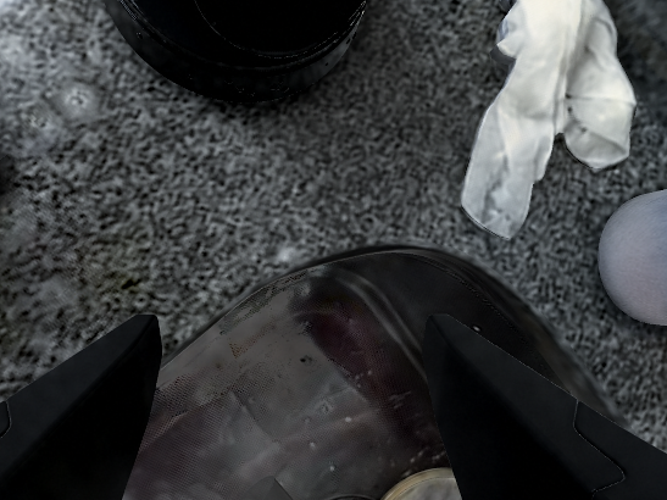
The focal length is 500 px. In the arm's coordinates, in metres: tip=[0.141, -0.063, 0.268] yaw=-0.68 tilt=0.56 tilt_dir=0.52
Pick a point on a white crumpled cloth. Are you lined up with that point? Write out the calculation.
White crumpled cloth: at (579, 56)
Going straight down, the gripper lands at: (217, 302)
Gap right in the picture ≈ 0.133 m
Gap up in the picture ≈ 0.103 m
Picture right, in the arm's axes = (cos(yaw), sin(yaw)) = (cos(-0.68), sin(-0.68)) = (0.778, -0.629)
Picture up, in the arm's axes = (-sin(yaw), cos(yaw)) = (0.629, 0.778)
Move = gap right * picture right + gap up * picture up = 0.133 * (0.778, -0.629) + 0.103 * (0.629, 0.778) = (0.168, -0.004) m
New position = tip + move = (0.141, -0.063) + (0.168, -0.004) = (0.309, -0.067) m
Length of the move = sqrt(0.168^2 + (-0.004)^2) = 0.168 m
Lined up (within 0.02 m)? 0.168 >= 0.02, so no
